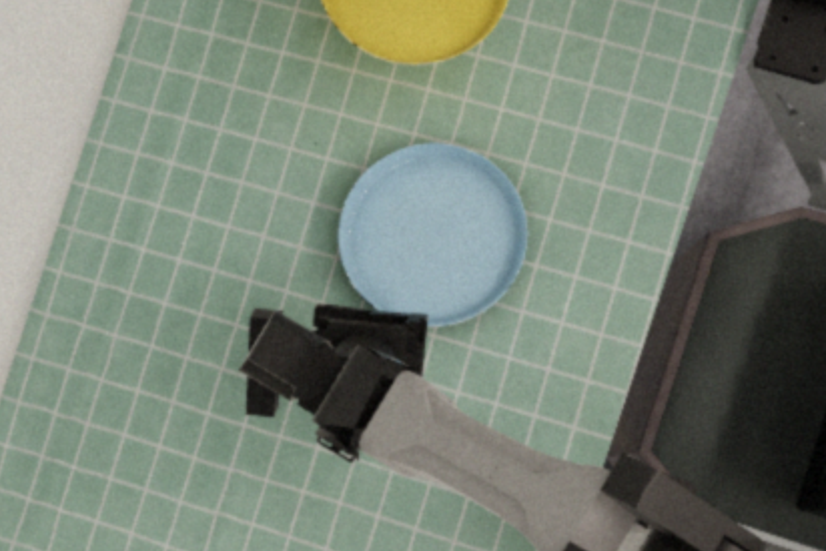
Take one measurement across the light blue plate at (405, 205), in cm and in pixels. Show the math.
True size ≈ 18.3 cm
Opposite edges: (339, 235), (527, 235)
Size in the image = 527 - 339 = 188 px
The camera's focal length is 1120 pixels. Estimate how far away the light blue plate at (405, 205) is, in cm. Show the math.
Depth = focal length · true size / size in the image = 1120 · 18.3 / 188 = 109.0 cm
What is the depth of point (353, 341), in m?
0.956
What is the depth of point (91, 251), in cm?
117.2
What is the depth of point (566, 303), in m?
1.100
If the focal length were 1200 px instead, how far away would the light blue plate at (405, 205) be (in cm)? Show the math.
Depth = focal length · true size / size in the image = 1200 · 18.3 / 188 = 116.8 cm
